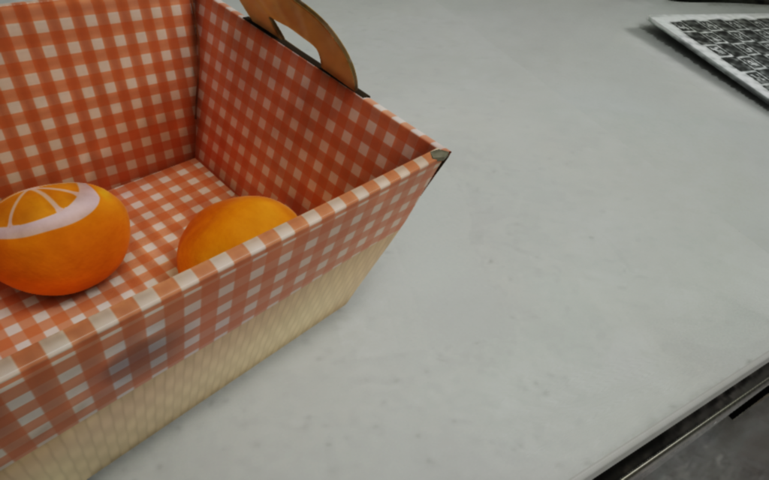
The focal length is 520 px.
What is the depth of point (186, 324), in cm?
14.8
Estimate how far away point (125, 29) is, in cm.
25.4
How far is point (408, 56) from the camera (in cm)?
48.4
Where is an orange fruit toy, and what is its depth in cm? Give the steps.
Position in the image: (58, 254)
Endpoints: (65, 183), (65, 294)
Span in the image = 294 − 183 = 111 px
Actual span ≈ 4.6 cm
Depth = focal length × actual span ÷ span in the image = 520 × 4.6 ÷ 111 = 21.5 cm
